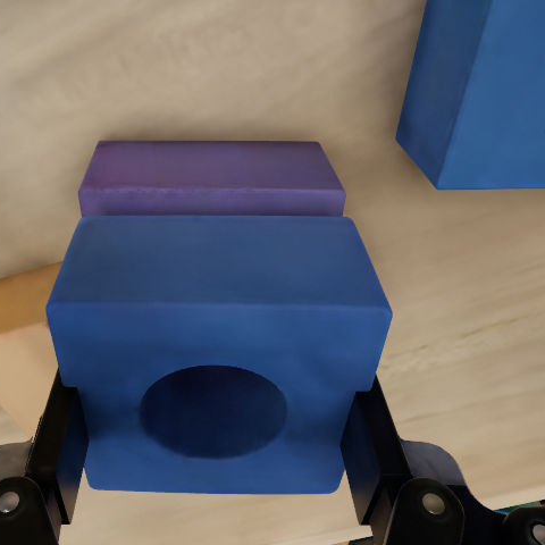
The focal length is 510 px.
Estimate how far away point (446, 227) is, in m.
0.195
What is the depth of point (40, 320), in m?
0.173
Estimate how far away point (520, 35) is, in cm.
11.9
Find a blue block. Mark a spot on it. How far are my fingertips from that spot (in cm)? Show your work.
Where the fingertips would meet: at (213, 355), depth ~ 14.8 cm
Blue block: at (196, 371), depth ~ 16.7 cm
Forward = object depth - fingertip depth = 16.7 - 14.8 = 1.9 cm
Right of the fingertips ~ -0.5 cm
Down from the fingertips ~ 0.9 cm
Straight-line distance = sqrt(forward**2 + right**2 + down**2) = sqrt(1.9**2 + (-0.5)**2 + 0.9**2) = 2.2 cm
